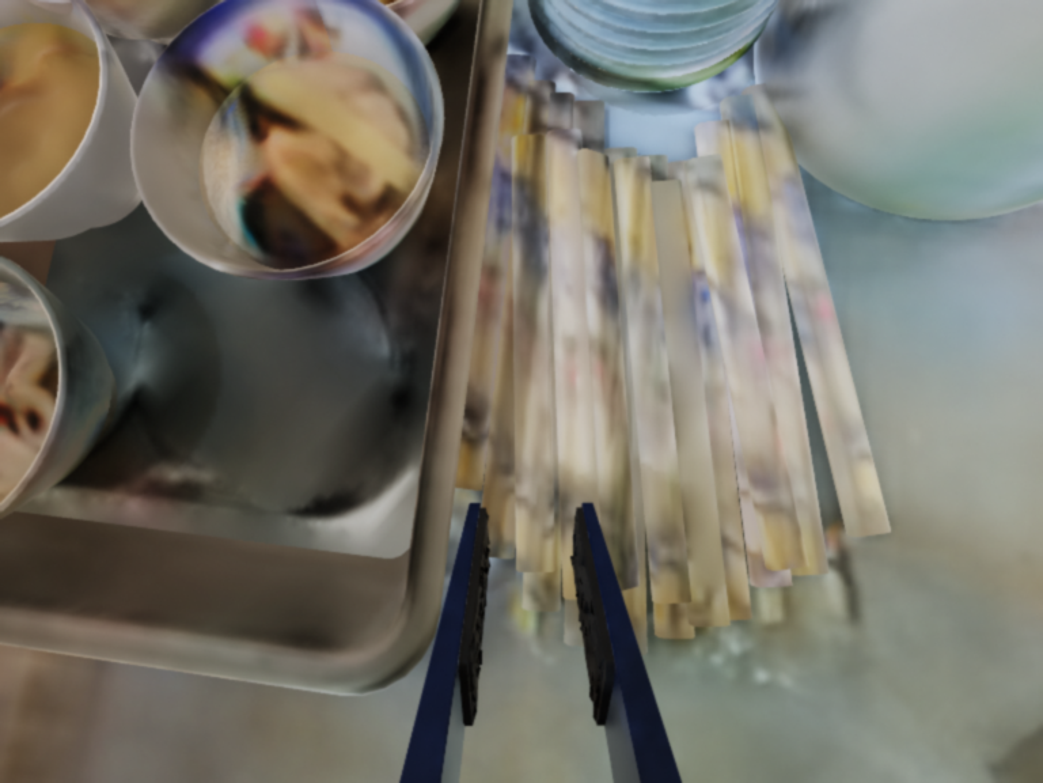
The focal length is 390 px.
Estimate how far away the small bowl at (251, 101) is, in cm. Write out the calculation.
Real size ≈ 12.4 cm
Opposite edges: (130, 140), (442, 140)
Size in pixels = 442 − 130 = 312 px
Depth = focal length × real size ÷ size in pixels = 390 × 12.4 ÷ 312 = 15.5 cm
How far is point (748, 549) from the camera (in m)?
0.181
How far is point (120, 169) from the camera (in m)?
0.183
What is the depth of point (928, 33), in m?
0.140
